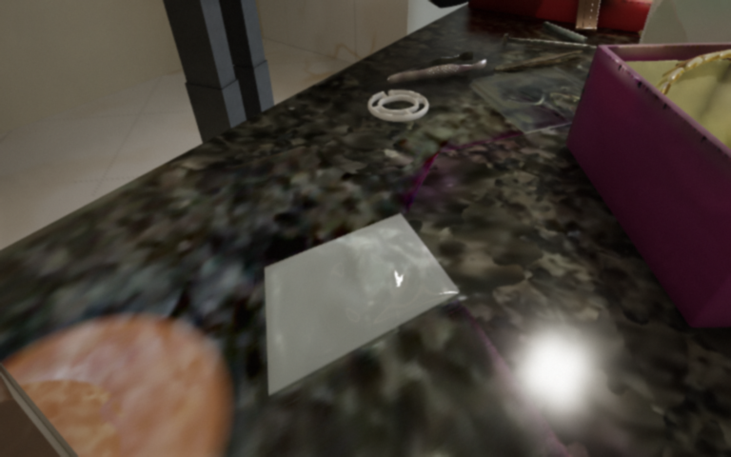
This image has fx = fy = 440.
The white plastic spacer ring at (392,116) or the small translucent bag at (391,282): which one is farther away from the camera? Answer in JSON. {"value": "white plastic spacer ring"}
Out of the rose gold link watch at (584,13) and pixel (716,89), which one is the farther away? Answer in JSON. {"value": "rose gold link watch at (584,13)"}
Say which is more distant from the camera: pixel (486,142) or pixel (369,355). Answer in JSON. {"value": "pixel (486,142)"}
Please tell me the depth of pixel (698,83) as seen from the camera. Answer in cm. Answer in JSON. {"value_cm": 18.9}
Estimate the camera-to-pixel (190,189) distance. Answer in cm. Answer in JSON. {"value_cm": 19.0}
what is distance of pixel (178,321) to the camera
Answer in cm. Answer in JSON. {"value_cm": 13.8}
